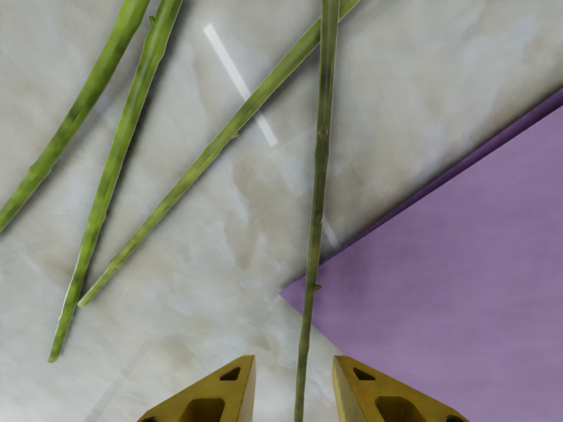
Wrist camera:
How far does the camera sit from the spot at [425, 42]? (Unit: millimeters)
approximately 69 mm
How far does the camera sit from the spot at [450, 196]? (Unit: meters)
approximately 0.076 m
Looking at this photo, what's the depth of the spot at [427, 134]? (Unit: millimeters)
approximately 78 mm
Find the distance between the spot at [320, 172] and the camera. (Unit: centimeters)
approximately 6.2 cm
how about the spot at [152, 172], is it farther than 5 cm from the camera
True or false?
true
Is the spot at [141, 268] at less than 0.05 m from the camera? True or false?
false
